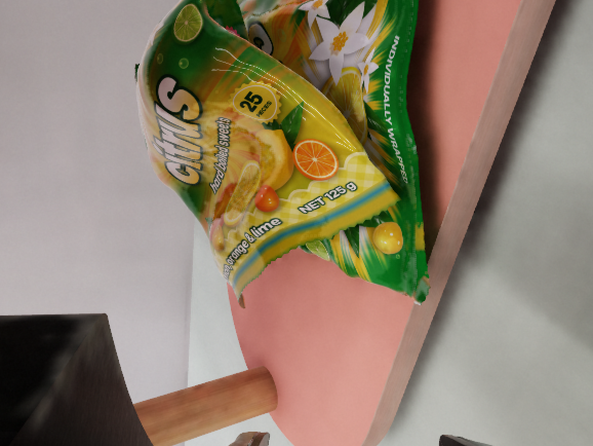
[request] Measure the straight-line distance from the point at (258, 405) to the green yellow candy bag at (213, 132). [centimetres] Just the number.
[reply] 18.7
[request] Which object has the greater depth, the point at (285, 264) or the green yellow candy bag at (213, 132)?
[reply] point at (285, 264)
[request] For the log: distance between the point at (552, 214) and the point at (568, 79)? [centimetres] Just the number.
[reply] 4.5
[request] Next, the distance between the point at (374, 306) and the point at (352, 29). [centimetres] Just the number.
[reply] 11.3
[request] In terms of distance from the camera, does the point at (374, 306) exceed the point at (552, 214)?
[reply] yes
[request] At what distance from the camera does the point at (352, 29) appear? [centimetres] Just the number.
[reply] 19.4
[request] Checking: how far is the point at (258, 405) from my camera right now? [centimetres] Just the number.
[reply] 33.1
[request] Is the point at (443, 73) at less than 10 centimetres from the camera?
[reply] no
